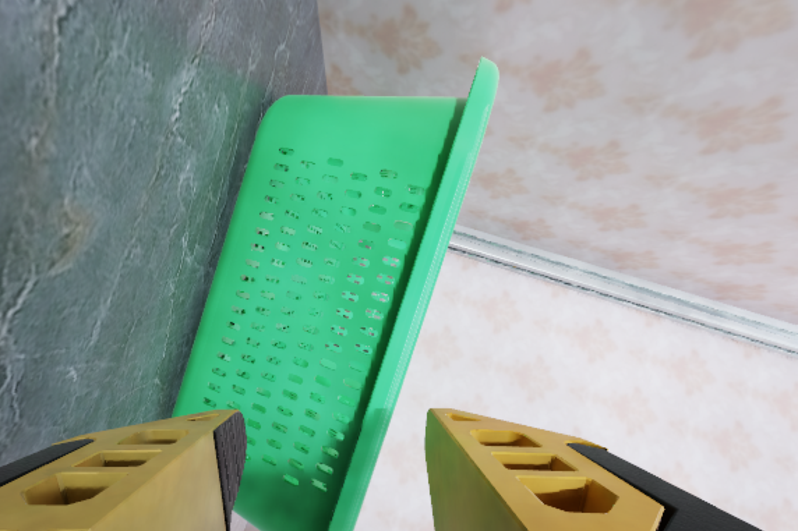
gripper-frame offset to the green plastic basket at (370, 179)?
12mm right, then 55mm up, then 80mm forward
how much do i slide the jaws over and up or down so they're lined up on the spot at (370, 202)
12mm right, then 46mm up
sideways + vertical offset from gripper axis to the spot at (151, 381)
81mm left, then 26mm down
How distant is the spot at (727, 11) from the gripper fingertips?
311mm
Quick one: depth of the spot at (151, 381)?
175mm
